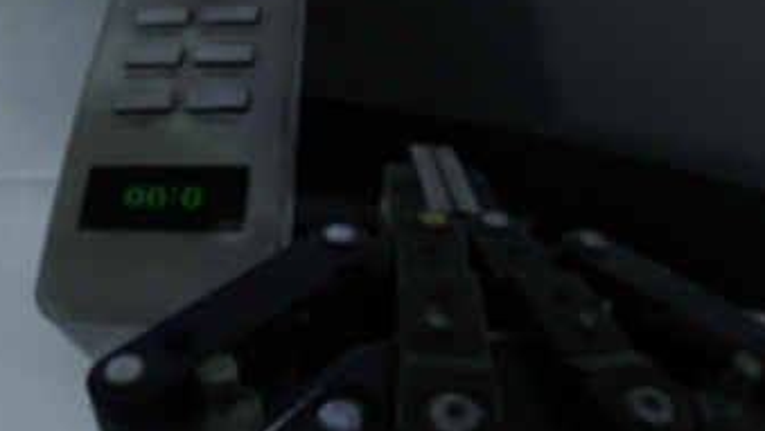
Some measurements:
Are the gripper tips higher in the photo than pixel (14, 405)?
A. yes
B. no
A. yes

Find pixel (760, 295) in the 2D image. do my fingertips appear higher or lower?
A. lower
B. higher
B. higher

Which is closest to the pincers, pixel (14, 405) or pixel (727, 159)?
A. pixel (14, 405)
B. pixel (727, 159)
B. pixel (727, 159)

